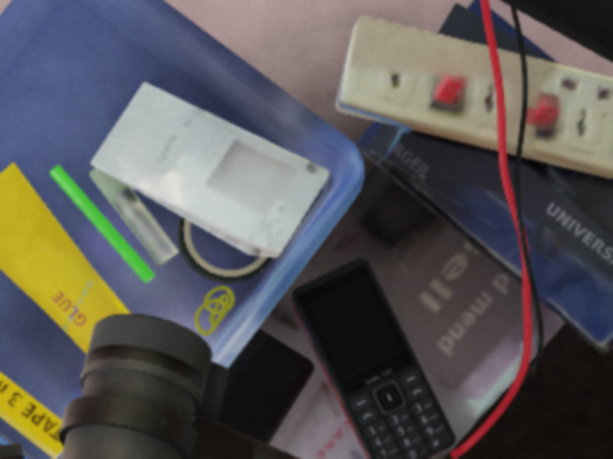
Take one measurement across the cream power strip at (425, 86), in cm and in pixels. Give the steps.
Actual size ≈ 5.3 cm
Opposite edges: (415, 130), (438, 33)
Size in pixels = √((438 − 415)² + (130 − 33)²) = 100 px
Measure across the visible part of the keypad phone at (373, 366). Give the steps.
Actual size ≈ 4.8 cm
Opposite edges: (332, 387), (411, 348)
Size in pixels = √((411 − 332)² + (387 − 348)²) = 88 px
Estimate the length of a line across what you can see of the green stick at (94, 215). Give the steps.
Actual size ≈ 7.9 cm
Opposite edges: (53, 168), (150, 278)
Size in pixels = √((150 − 53)² + (278 − 168)²) = 147 px
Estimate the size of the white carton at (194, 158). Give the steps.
Actual size ≈ 11.2 cm
Opposite edges: (120, 116), (300, 219)
Size in pixels = √((300 − 120)² + (219 − 116)²) = 207 px
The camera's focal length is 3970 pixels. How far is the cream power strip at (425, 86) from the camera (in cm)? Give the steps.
Distance = focal length × actual size ÷ size in pixels = 3970 × 5.3 ÷ 100 = 210.4 cm
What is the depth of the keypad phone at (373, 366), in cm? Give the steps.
Distance = focal length × actual size ÷ size in pixels = 3970 × 4.8 ÷ 88 = 216.5 cm
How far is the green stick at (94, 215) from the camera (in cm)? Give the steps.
Distance = focal length × actual size ÷ size in pixels = 3970 × 7.9 ÷ 147 = 213.4 cm
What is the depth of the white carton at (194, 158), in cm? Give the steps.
Distance = focal length × actual size ÷ size in pixels = 3970 × 11.2 ÷ 207 = 214.8 cm
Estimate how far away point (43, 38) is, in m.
2.175
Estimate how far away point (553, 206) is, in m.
2.143
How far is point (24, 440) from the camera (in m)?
2.132
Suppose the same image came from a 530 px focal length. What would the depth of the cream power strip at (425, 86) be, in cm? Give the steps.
Distance = focal length × actual size ÷ size in pixels = 530 × 5.3 ÷ 100 = 28.1 cm
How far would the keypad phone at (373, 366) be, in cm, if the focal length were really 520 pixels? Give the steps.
Distance = focal length × actual size ÷ size in pixels = 520 × 4.8 ÷ 88 = 28.4 cm
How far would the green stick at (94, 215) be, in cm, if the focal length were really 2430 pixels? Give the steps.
Distance = focal length × actual size ÷ size in pixels = 2430 × 7.9 ÷ 147 = 130.6 cm
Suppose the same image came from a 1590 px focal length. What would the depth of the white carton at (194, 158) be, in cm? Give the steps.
Distance = focal length × actual size ÷ size in pixels = 1590 × 11.2 ÷ 207 = 86.0 cm
